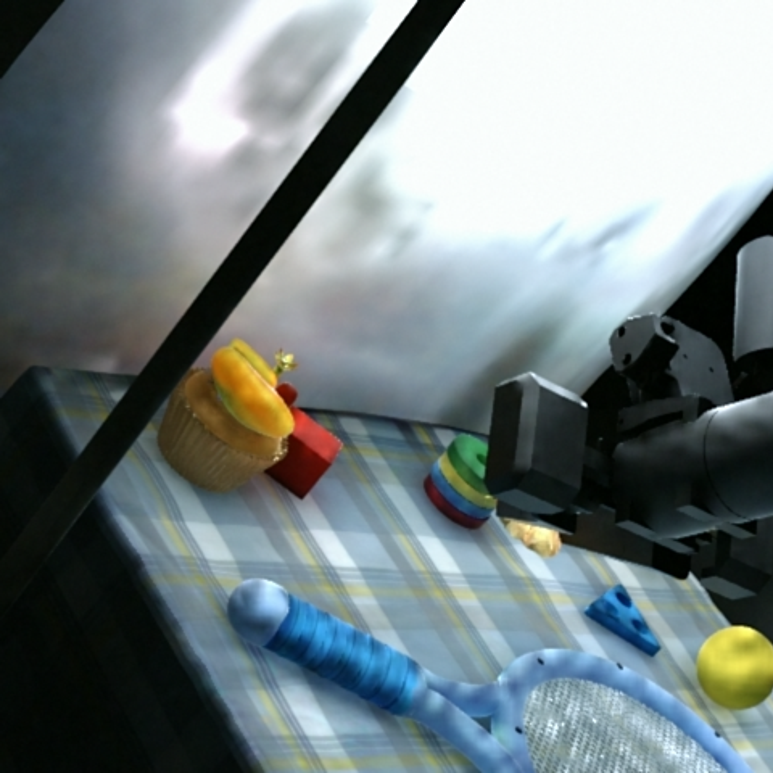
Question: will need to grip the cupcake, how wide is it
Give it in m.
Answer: 0.065

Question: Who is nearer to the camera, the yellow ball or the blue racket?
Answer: blue racket

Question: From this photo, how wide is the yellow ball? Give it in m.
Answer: 0.048

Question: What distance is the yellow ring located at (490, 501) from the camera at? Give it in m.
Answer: 1.177

